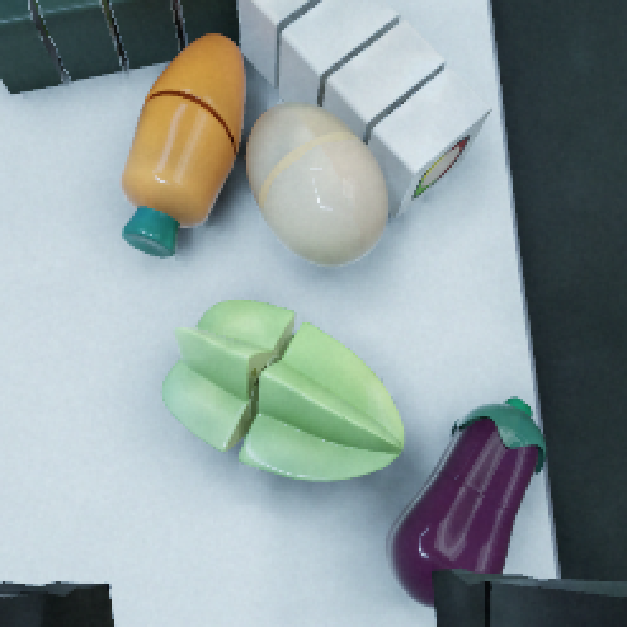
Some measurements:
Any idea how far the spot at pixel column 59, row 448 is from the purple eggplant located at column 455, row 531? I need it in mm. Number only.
137

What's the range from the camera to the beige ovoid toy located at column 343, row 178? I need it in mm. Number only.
217

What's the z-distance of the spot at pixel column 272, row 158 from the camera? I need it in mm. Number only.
225

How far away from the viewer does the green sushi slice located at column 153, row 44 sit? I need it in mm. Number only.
262

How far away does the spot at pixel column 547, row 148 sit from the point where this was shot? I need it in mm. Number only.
285

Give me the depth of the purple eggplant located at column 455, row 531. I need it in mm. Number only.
199

